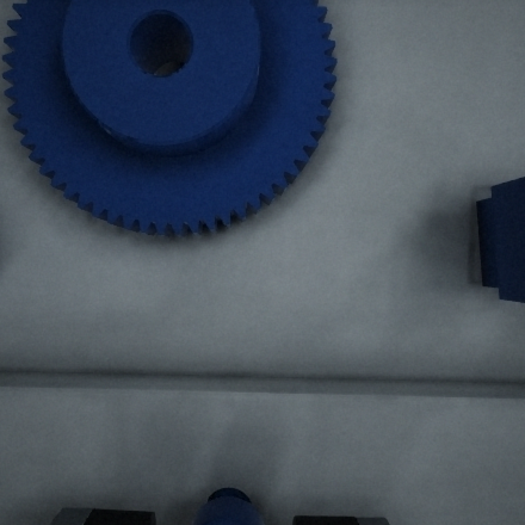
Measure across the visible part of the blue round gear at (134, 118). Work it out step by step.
Actual size ≈ 5.9 cm
Endpoints: (17, 118), (327, 118)
Apparent size = 327 − 17 = 310 px
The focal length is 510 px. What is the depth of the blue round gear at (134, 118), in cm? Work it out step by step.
Depth = focal length × actual size / apparent size = 510 × 5.9 / 310 = 9.7 cm
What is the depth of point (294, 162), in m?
0.099
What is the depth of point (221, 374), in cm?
10.7
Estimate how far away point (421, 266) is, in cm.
10.6
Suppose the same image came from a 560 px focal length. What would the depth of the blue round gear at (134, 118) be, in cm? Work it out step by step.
Depth = focal length × actual size / apparent size = 560 × 5.9 / 310 = 10.7 cm
